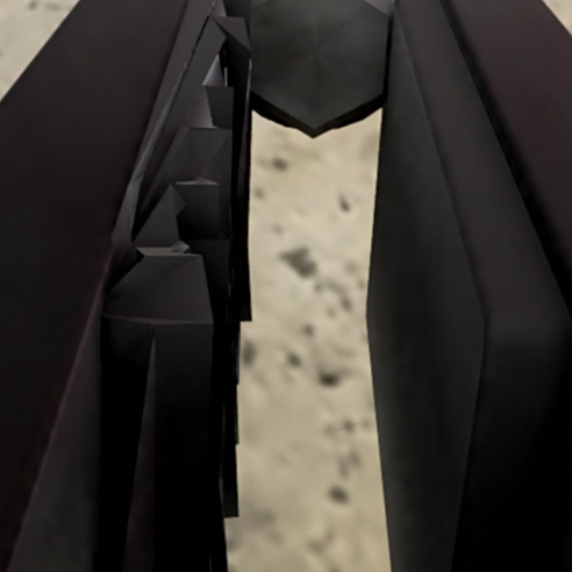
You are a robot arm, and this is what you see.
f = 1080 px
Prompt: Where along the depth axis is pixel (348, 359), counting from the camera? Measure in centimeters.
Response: The estimated depth of pixel (348, 359) from the camera is 14.4 cm.

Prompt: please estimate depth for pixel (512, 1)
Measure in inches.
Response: In this image, the depth of pixel (512, 1) is roughly 2.7 in.

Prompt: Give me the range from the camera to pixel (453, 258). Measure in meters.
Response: The depth of pixel (453, 258) is 0.044 m.

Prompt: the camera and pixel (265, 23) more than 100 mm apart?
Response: No.

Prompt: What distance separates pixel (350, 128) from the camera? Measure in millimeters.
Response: The camera is separated from pixel (350, 128) by 171 mm.

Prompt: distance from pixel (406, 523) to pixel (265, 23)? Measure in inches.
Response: The estimated distance from pixel (265, 23) to pixel (406, 523) is 1.4 in.

